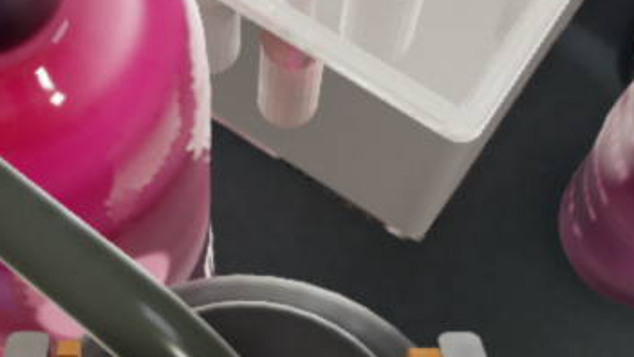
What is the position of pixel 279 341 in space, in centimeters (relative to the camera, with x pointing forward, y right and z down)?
(12.9, -0.3, 1.5)

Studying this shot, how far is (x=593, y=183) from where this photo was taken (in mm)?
374

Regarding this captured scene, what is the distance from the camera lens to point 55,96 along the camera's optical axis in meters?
0.21

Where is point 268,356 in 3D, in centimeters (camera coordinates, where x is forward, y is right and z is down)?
(12.9, -0.4, 1.6)

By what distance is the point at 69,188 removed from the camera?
0.21 metres

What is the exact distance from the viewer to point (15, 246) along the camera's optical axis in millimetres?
98

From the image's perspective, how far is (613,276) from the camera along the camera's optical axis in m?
0.40

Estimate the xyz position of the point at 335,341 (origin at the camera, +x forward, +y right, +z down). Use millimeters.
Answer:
(130, 2, 15)

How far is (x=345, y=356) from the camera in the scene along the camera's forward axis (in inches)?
5.10

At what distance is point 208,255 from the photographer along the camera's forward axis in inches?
12.70

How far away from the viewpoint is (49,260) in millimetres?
97

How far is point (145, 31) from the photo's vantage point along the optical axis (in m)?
0.21
